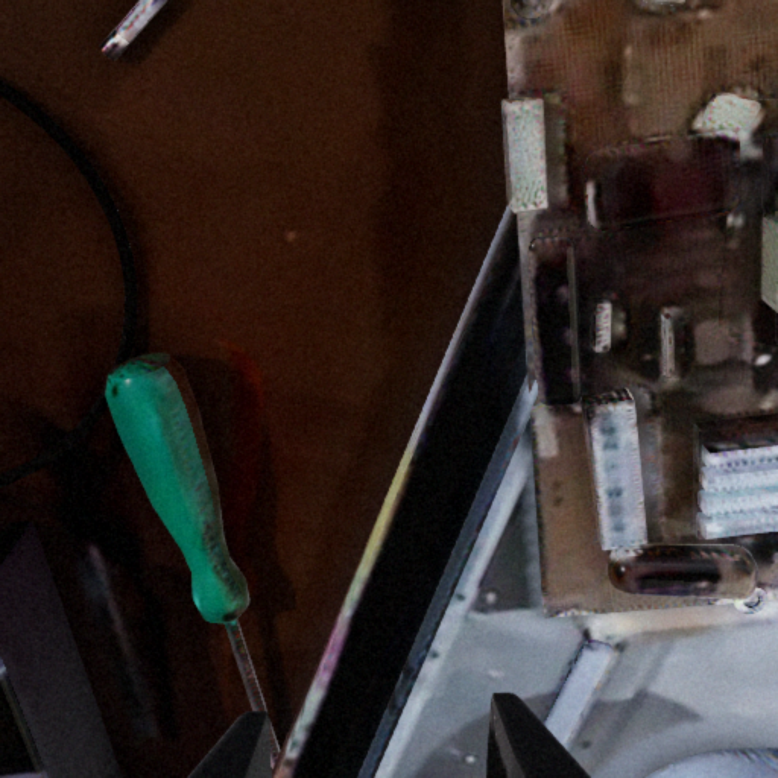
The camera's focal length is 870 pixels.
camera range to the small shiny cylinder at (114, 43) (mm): 196
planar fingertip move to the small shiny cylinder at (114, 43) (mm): 60 to the left / 82 up
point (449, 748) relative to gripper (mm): 19 to the right / 109 down / 110 forward
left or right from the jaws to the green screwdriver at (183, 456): left
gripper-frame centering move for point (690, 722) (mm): 89 to the right / 100 down
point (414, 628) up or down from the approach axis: down
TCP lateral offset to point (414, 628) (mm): 9 to the right
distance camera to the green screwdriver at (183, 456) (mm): 222
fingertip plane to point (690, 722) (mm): 110
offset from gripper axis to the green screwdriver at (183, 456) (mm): 51 to the left / 17 down
